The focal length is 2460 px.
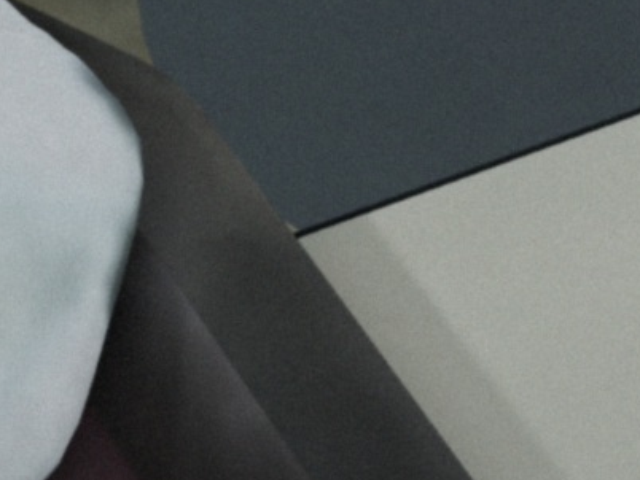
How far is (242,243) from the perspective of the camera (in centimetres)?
42.1

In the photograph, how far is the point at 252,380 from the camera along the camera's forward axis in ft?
1.324

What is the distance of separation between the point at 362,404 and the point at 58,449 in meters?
0.050

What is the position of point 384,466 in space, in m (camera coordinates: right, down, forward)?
(0.010, 0.036, 0.393)

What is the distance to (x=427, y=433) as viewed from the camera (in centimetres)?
39.7

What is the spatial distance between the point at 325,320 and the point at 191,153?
44 mm

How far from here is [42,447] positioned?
1.277 ft

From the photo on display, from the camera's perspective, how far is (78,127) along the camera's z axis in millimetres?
413

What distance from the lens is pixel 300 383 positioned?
0.403 metres

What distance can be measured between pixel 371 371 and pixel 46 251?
57mm

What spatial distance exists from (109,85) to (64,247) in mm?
52

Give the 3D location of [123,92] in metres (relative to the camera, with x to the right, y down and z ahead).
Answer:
(-0.035, -0.026, 0.443)

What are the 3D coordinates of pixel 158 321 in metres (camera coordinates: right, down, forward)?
(-0.027, 0.014, 0.415)

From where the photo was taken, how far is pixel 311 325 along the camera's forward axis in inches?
16.15

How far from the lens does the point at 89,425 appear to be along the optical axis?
414mm

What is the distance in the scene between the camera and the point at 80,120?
414mm
